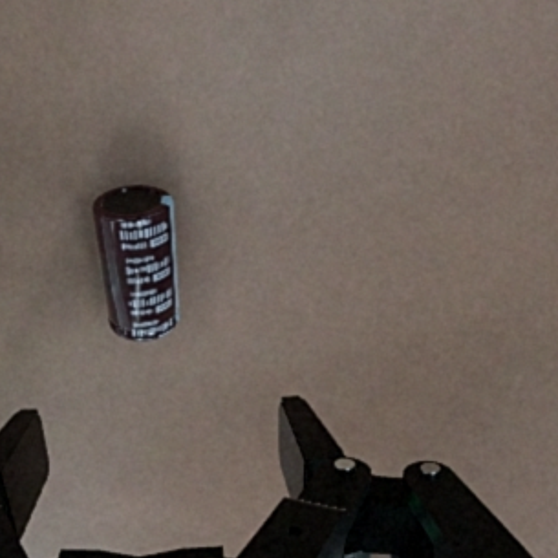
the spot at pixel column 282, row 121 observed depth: 0.21 meters
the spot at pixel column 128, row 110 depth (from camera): 0.20 meters
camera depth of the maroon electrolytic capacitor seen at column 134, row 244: 0.19 meters
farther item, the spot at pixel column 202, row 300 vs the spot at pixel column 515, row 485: The spot at pixel column 515, row 485
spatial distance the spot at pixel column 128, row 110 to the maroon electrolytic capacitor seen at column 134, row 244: 0.05 meters
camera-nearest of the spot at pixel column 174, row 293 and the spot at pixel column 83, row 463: The spot at pixel column 174, row 293
